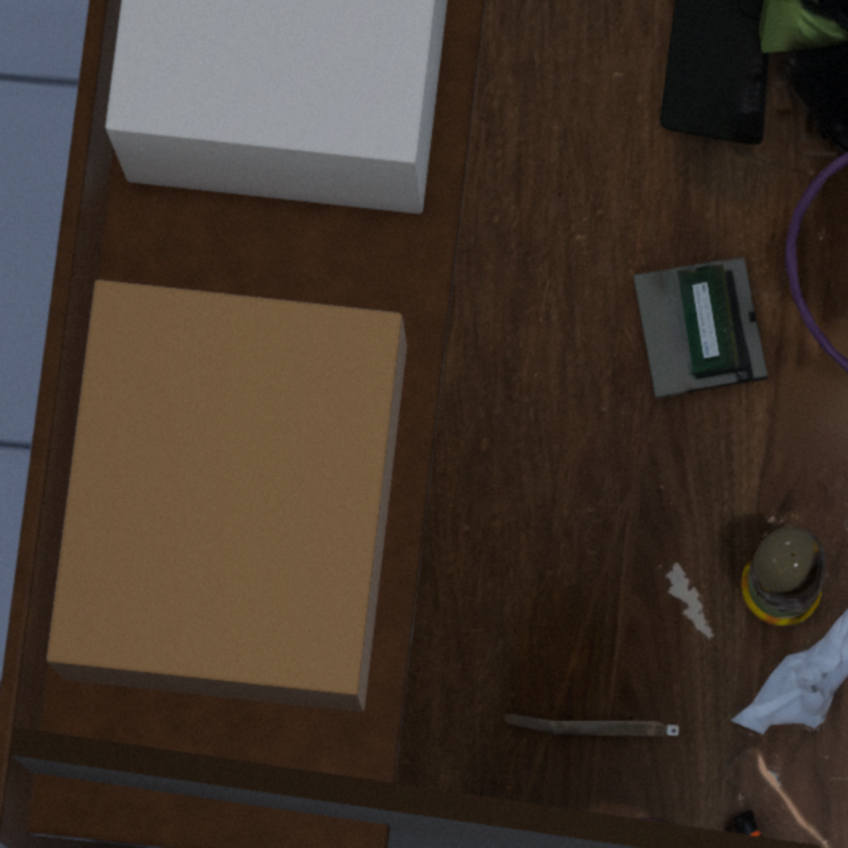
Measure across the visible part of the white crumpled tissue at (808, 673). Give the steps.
Real size: about 3.8 cm
Edges: (788, 656), (833, 694)
Apparent size = sqrt((833 - 788)^2 + (694 - 656)^2) = 59 px
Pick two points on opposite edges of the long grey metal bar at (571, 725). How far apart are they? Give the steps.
Real size: about 11.1 cm
Edges: (505, 722), (678, 731)
Apparent size = sqrt((678 - 505)^2 + (731 - 722)^2) = 173 px
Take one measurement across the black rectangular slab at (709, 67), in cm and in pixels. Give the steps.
Real size: about 6.5 cm
Edges: (668, 63), (767, 75)
Apparent size = sqrt((767 - 668)^2 + (75 - 63)^2) = 100 px
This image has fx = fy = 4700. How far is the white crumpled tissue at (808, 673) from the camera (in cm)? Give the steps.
Depth = focal length * real size / apparent size = 4700 * 3.8 / 59 = 302.7 cm
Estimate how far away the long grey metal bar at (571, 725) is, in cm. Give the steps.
Depth = focal length * real size / apparent size = 4700 * 11.1 / 173 = 301.6 cm
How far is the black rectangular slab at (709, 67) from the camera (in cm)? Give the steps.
Depth = focal length * real size / apparent size = 4700 * 6.5 / 100 = 305.5 cm
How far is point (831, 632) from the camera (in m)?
3.02
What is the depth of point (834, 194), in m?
3.06
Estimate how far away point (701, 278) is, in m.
3.05
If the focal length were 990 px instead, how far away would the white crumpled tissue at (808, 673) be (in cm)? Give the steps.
Depth = focal length * real size / apparent size = 990 * 3.8 / 59 = 63.8 cm
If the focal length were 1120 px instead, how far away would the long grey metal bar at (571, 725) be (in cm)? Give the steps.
Depth = focal length * real size / apparent size = 1120 * 11.1 / 173 = 71.9 cm
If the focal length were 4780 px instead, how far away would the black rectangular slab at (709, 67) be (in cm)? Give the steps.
Depth = focal length * real size / apparent size = 4780 * 6.5 / 100 = 310.7 cm
